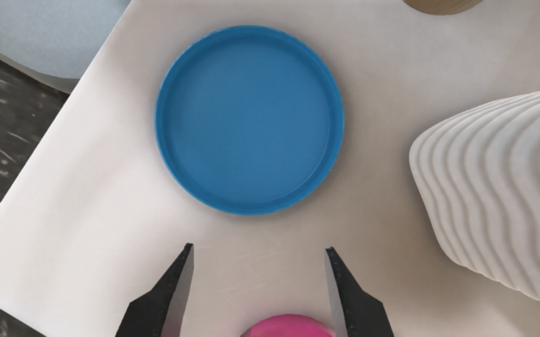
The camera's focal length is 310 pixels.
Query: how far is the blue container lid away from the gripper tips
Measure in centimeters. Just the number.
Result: 12.5
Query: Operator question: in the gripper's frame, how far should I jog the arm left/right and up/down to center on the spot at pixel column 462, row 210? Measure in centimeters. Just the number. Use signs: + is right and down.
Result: 12.3, 2.0
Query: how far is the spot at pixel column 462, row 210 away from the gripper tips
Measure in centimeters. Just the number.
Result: 13.5
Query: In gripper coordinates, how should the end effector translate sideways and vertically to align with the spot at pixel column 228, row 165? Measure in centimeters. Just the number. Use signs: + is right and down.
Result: -2.6, 1.5
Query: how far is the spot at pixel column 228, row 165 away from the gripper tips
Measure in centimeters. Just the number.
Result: 10.5
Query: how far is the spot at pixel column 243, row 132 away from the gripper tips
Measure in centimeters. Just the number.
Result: 11.4
